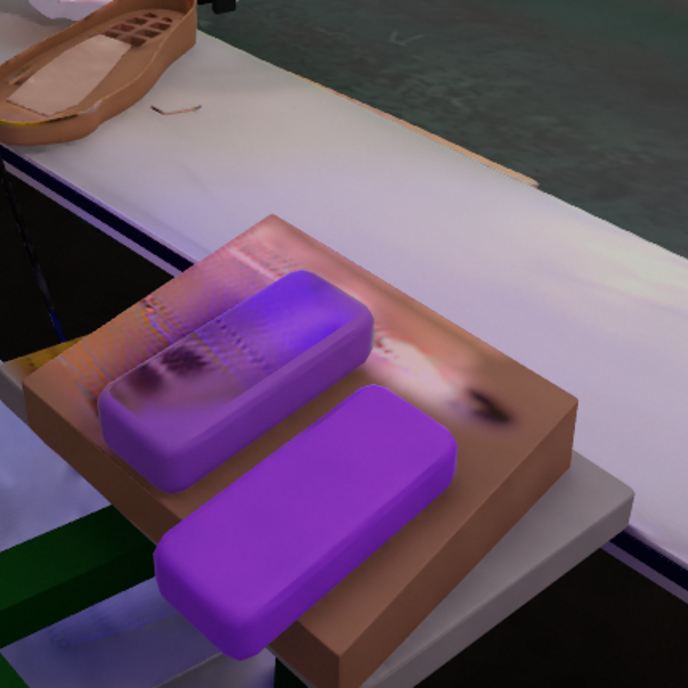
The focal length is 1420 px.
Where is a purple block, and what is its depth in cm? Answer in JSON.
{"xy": [325, 496], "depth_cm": 49.7}
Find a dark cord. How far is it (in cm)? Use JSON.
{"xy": [56, 325], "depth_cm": 81.7}
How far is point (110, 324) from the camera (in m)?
0.621
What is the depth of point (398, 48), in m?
1.302
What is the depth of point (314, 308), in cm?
59.1
